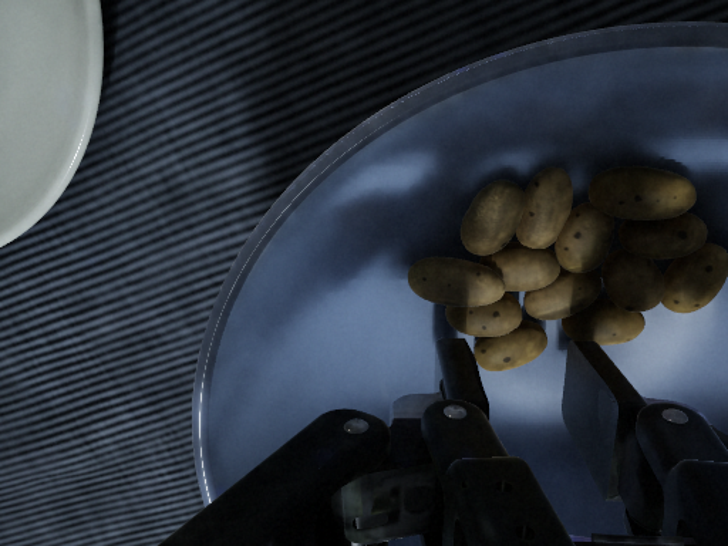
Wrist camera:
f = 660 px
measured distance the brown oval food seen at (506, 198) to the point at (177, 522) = 16.3 centimetres
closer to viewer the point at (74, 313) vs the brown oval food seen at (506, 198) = the brown oval food seen at (506, 198)
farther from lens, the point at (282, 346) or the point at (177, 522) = the point at (177, 522)
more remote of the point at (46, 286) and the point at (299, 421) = the point at (46, 286)
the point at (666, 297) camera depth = 16.1 centimetres
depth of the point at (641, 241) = 15.5 centimetres
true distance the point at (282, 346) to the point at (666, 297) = 9.3 centimetres
